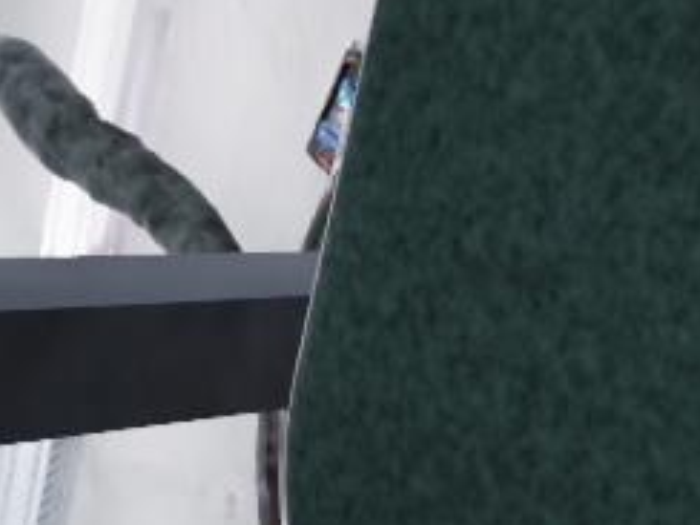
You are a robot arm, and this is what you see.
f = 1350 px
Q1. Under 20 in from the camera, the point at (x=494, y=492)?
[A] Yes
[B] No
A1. [A]

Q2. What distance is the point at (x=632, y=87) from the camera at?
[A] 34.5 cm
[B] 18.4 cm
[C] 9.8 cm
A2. [A]

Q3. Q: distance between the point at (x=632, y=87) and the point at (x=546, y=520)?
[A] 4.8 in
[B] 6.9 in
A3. [A]

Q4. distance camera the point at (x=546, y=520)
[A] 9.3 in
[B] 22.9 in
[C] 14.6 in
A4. [C]

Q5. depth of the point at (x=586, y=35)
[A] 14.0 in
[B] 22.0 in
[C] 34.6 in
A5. [A]

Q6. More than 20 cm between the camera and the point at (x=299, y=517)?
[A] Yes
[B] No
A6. [A]

